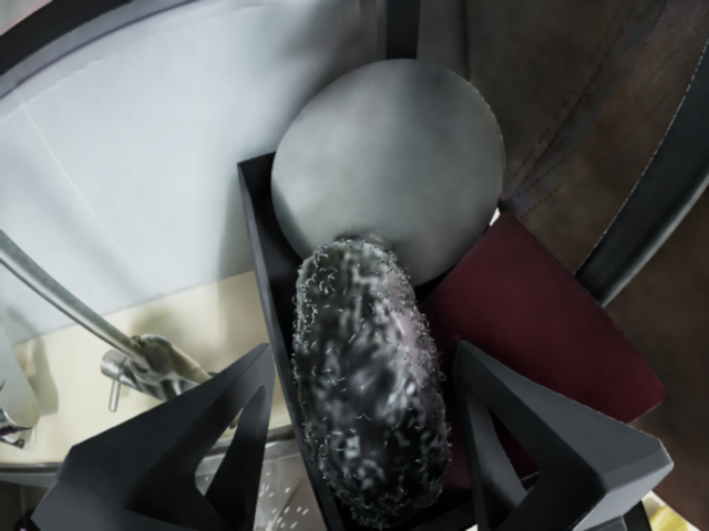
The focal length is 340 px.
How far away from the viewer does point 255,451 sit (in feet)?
0.288

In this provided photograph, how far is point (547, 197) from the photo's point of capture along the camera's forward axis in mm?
173

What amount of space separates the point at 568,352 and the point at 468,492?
6.4 centimetres

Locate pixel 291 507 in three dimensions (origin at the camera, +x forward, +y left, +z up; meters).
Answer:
(0.359, 0.082, -0.317)

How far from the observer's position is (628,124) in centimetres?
9.0

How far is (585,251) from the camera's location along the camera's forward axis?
5.97 inches

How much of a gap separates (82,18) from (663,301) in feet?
0.925

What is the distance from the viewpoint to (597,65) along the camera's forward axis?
91 millimetres

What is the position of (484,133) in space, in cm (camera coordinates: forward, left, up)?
(12.6, -5.4, 5.5)

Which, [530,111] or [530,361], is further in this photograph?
[530,111]

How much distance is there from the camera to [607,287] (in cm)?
8.3

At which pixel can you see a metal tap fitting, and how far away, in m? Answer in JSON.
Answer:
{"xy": [114, 362], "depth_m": 0.162}

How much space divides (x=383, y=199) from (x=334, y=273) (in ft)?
0.185

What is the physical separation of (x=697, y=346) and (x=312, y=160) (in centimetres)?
19.7

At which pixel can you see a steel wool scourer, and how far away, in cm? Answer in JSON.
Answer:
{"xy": [346, 363], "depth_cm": 9.6}

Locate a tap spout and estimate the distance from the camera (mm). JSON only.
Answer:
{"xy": [14, 253], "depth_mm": 71}

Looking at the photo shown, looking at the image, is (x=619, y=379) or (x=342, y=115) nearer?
(x=619, y=379)

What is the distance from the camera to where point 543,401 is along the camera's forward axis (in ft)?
0.202

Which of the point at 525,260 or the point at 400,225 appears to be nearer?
the point at 525,260

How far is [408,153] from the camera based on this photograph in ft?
0.467
